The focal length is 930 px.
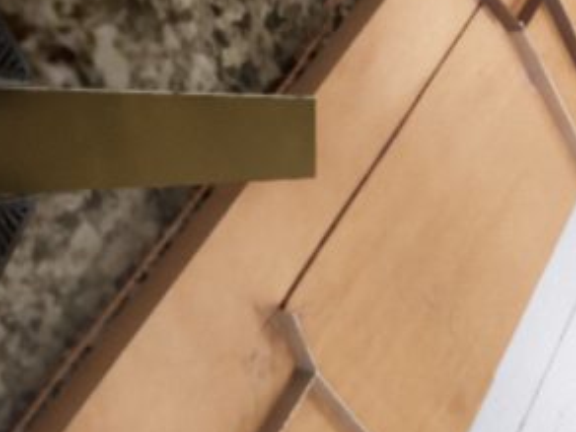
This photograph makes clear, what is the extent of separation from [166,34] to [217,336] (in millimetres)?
99

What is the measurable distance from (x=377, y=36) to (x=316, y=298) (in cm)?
10.1

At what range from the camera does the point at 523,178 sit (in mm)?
419

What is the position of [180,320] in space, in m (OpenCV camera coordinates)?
(-0.033, 0.032, 0.290)

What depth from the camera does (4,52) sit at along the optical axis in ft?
0.590

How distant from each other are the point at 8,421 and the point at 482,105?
23.1 centimetres

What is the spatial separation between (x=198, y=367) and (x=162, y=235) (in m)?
0.043

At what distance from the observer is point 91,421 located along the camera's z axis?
10.63 inches

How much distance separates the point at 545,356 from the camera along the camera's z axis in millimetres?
437

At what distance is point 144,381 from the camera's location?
28.2 cm

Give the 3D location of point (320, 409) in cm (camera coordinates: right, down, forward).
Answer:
(1.2, 6.8, 33.5)

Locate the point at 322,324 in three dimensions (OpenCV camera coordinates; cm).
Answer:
(1.2, 3.8, 33.3)

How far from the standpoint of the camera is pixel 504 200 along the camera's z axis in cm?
40.9

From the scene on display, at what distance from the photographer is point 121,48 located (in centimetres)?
28.8

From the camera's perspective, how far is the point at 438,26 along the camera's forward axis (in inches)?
14.67

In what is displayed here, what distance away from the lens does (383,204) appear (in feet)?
1.160
